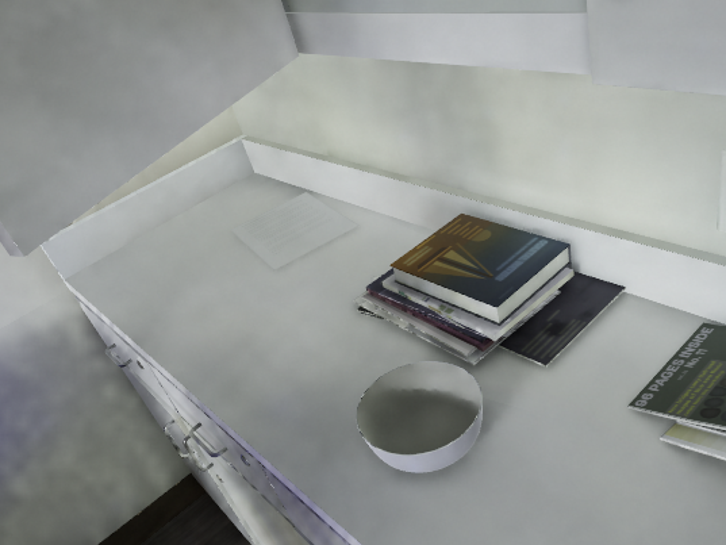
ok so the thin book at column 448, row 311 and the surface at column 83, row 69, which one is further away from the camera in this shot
the thin book at column 448, row 311

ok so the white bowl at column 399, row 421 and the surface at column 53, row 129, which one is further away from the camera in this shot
the white bowl at column 399, row 421

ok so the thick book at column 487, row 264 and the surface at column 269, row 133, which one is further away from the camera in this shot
the surface at column 269, row 133

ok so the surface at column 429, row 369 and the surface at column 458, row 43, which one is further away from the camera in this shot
the surface at column 429, row 369

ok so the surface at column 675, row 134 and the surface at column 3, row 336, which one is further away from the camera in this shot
the surface at column 3, row 336

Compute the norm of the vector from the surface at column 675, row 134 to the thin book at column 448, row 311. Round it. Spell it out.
forty-two centimetres

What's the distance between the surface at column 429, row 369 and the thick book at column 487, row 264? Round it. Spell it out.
twenty-three centimetres

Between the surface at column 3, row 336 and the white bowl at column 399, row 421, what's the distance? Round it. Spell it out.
one hundred fourteen centimetres

